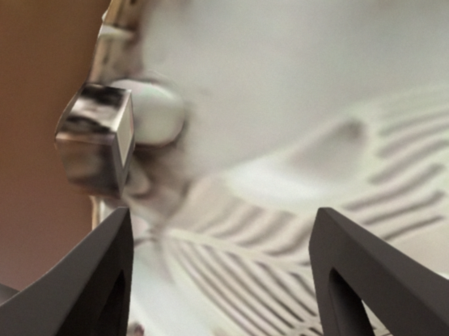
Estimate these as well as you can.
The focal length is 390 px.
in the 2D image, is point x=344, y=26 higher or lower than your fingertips Higher
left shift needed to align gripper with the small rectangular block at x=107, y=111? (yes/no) Yes
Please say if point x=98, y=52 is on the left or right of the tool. Left
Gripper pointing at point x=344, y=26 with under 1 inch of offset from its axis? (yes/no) No
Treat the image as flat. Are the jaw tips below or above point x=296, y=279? Above
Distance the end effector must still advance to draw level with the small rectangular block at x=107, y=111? 2.2 inches
